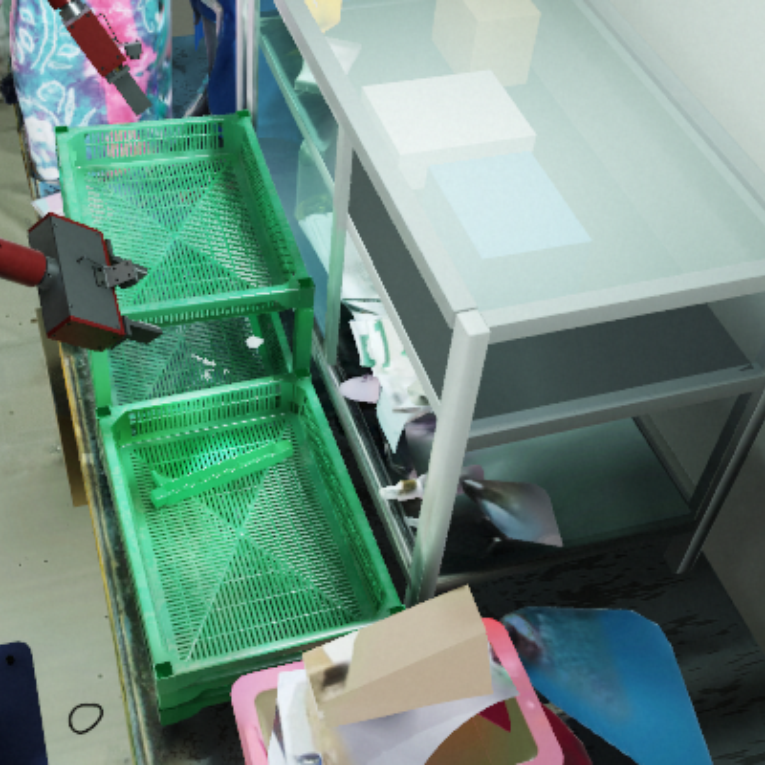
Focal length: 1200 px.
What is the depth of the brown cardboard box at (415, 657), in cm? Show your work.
Real size ~ 19.6 cm
Endpoints: (310, 687), (487, 637)
Apparent size = sqrt((487 - 310)**2 + (687 - 637)**2) = 184 px
Distance = focal length * real size / apparent size = 1200 * 19.6 / 184 = 127.8 cm
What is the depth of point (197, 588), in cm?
145.1
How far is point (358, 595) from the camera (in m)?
1.449
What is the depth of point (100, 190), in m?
1.770
